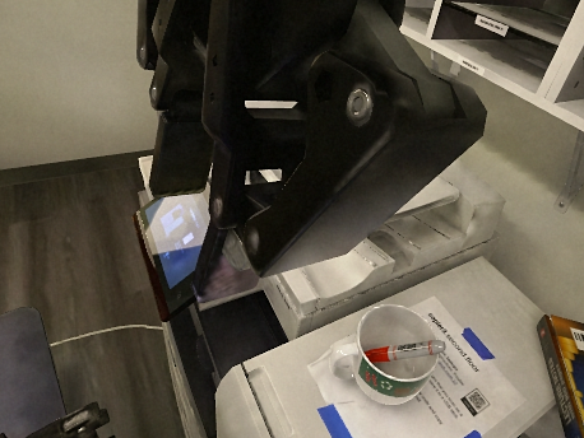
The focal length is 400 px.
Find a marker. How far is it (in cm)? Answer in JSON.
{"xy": [431, 345], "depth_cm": 55.9}
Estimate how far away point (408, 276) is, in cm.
77.6
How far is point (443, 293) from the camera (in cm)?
76.9
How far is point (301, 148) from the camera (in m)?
0.12
